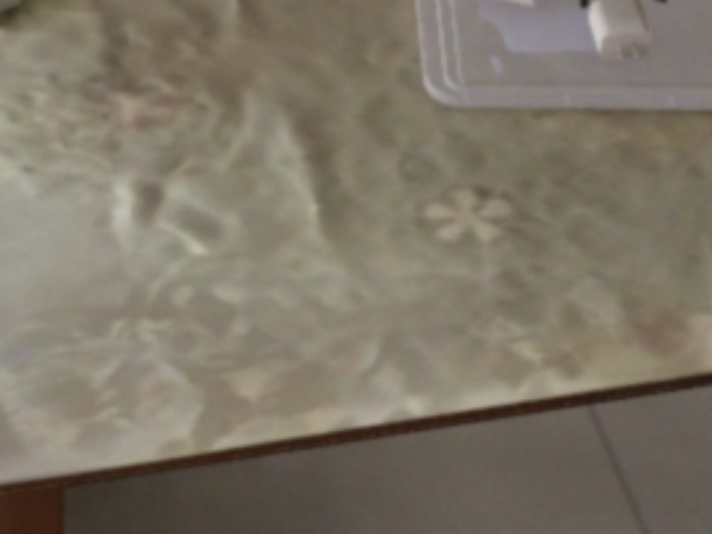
How far away from the viewer does the point at (366, 222) sit, in cm?
Answer: 348
How much distance separates the camera from the point at (440, 167), in cm?
Answer: 353
Camera distance of the point at (224, 195), in cm?
Answer: 349
Guess how far the point at (271, 261) is from the lens. [cm]
Answer: 344
Would the point at (114, 22) be more than 300 centimeters from the camera in this shot? (Y/N)
Answer: Y
